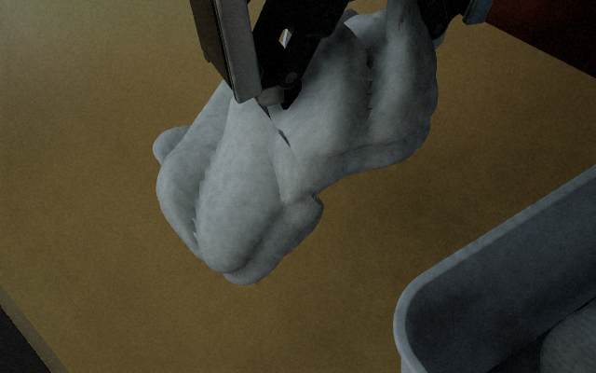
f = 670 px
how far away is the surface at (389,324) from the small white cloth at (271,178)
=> 18.6 centimeters
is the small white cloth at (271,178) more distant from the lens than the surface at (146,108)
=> no
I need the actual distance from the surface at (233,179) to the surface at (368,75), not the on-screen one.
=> 7.3 centimeters
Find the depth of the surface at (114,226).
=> 49.7 centimeters
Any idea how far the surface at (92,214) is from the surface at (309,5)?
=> 31.3 centimeters
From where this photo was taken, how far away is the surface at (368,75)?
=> 27.8 centimeters
